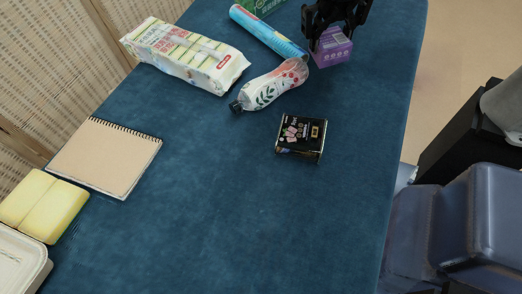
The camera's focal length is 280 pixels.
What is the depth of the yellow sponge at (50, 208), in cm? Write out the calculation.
True size ≈ 7.6 cm
Edge pixels: (39, 200), (71, 224)
Size in pixels = √((71 − 39)² + (224 − 200)²) = 40 px
Depth = focal length × true size ÷ size in pixels = 280 × 7.6 ÷ 40 = 53.2 cm
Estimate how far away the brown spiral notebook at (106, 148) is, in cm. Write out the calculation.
True size ≈ 15.7 cm
Edge pixels: (91, 188), (116, 124)
Size in pixels = √((116 − 91)² + (188 − 124)²) = 69 px
Depth = focal length × true size ÷ size in pixels = 280 × 15.7 ÷ 69 = 63.7 cm
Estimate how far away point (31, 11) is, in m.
0.82
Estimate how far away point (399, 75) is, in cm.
69.1
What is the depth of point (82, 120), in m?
1.09
